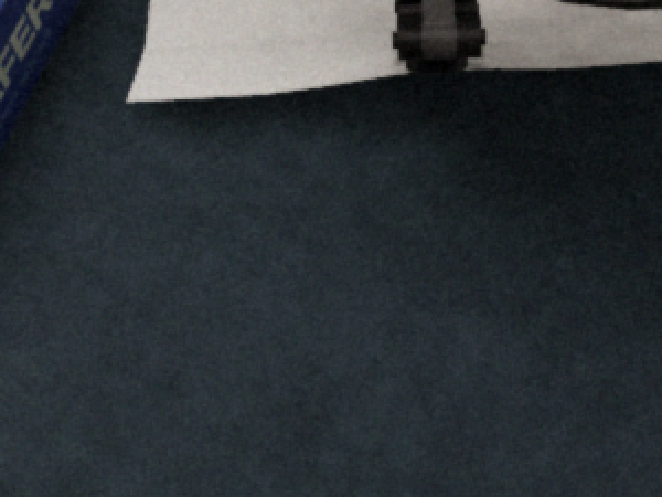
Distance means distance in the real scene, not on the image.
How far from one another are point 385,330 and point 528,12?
0.14 m

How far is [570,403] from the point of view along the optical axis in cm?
48.7

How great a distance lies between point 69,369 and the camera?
1.674 ft

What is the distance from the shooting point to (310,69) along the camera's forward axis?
53.1 centimetres

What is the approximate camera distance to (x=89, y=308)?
1.706 feet

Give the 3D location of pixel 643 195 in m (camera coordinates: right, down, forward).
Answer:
(0.113, -0.019, 0.518)

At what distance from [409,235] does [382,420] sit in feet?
0.23

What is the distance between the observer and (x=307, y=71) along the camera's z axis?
20.85 inches

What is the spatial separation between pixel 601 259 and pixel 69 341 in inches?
7.55

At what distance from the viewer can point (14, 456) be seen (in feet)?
1.63

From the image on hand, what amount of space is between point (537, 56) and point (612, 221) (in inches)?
2.59

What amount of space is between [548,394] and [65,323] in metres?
0.17

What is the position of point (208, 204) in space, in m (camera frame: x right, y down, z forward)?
(-0.046, -0.017, 0.534)

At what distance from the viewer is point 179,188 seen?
53.8 cm

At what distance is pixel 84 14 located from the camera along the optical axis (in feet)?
1.90

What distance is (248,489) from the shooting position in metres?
0.48

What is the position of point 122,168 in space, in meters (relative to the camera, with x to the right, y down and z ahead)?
(-0.079, -0.030, 0.544)

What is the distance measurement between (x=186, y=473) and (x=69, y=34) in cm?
19.2
